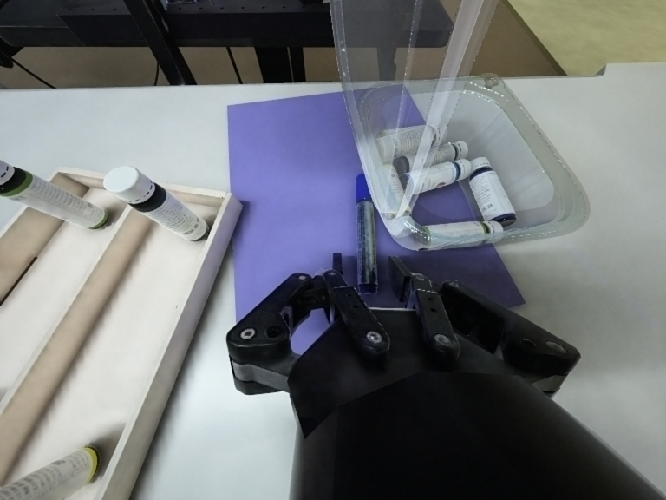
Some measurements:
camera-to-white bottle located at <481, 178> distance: 8.0 in
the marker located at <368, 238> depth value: 7.1 in
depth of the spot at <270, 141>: 9.7 in
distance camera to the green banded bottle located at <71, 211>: 6.7 in
